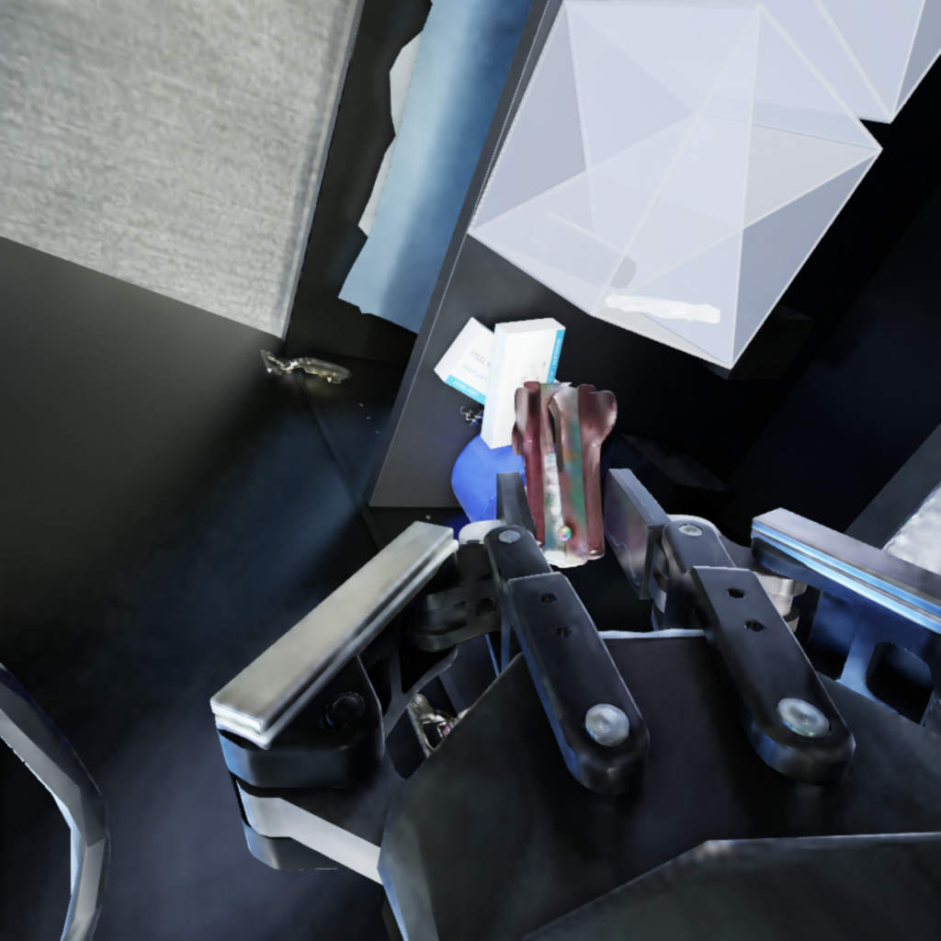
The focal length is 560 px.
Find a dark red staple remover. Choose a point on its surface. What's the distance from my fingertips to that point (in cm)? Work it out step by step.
Where the fingertips would meet: at (562, 498), depth ≈ 17.2 cm
Dark red staple remover: at (572, 485), depth ≈ 17.1 cm
Ahead = object depth − fingertip depth = 17.1 − 17.2 = -0.1 cm
Right of the fingertips ≈ 0.3 cm
Down from the fingertips ≈ -0.4 cm
Distance = √(ahead² + right² + down²) = √((-0.1)² + 0.3² + (-0.4)²) = 0.5 cm
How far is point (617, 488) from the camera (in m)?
0.16
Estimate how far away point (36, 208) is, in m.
0.67
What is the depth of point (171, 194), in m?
0.72
